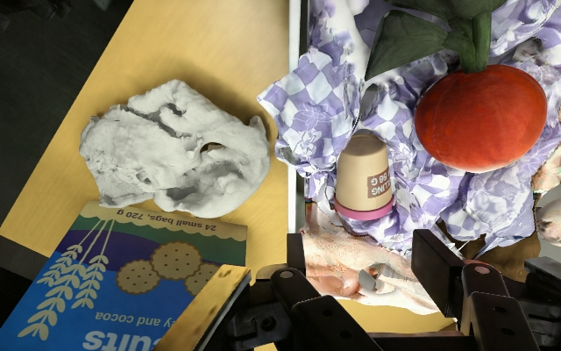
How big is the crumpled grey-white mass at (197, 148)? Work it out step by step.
Actual span ~ 21.7 cm
Edges: (80, 137), (269, 156)
Span in the image = sqrt((269 - 80)**2 + (156 - 137)**2) = 190 px
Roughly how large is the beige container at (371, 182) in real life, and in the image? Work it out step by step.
Actual span ~ 6.3 cm
Edges: (363, 133), (363, 210)
Span in the image = 210 - 133 = 77 px
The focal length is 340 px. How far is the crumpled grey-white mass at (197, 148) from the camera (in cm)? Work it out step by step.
Depth = focal length * actual span / span in the image = 340 * 21.7 / 190 = 38.8 cm
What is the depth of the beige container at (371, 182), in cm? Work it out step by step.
Depth = focal length * actual span / span in the image = 340 * 6.3 / 77 = 27.8 cm
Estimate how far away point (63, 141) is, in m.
0.440
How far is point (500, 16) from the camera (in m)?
0.213
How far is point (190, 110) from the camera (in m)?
0.351
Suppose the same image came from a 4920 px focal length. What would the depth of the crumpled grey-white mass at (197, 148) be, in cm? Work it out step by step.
Depth = focal length * actual span / span in the image = 4920 * 21.7 / 190 = 561.9 cm
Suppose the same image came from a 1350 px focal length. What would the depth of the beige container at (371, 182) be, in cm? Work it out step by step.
Depth = focal length * actual span / span in the image = 1350 * 6.3 / 77 = 110.5 cm
